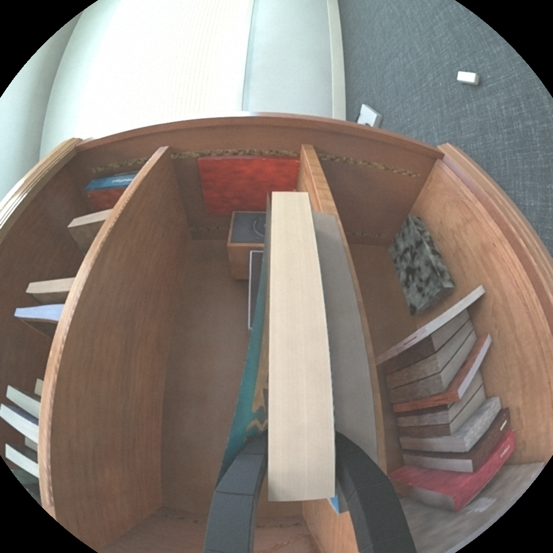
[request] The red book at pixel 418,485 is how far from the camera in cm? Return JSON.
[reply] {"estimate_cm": 20}
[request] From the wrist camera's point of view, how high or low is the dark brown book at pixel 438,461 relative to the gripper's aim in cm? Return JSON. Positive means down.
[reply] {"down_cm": 25}
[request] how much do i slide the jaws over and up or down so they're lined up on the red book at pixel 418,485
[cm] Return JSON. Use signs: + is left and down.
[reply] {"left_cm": -22, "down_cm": 27}
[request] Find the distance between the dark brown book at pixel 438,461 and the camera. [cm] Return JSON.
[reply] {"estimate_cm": 22}
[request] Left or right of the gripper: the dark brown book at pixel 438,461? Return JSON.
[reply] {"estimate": "right"}
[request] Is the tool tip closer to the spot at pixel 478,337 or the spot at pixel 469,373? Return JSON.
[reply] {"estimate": "spot at pixel 469,373"}
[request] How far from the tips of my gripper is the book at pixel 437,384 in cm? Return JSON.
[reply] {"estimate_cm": 33}
